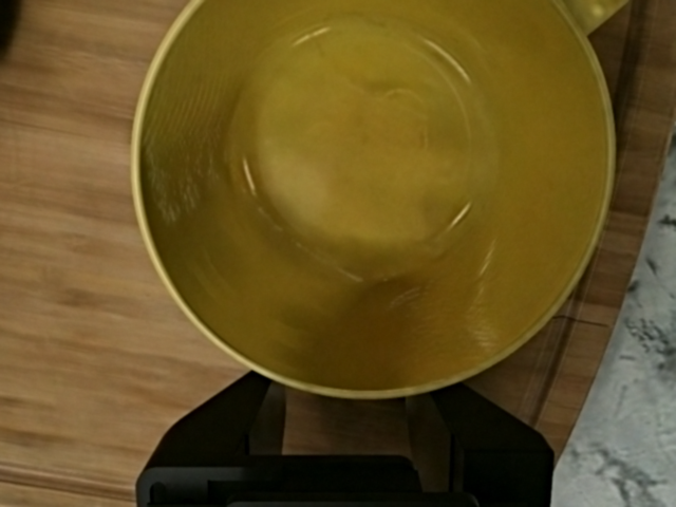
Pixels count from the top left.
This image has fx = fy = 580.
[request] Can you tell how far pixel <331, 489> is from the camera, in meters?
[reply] 0.117 m
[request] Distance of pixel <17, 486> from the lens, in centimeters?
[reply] 24.7 cm
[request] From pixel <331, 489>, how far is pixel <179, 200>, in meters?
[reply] 0.081 m
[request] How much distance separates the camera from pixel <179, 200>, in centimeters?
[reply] 15.0 cm
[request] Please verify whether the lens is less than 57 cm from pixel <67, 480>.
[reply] yes
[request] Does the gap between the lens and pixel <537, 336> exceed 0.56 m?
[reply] no
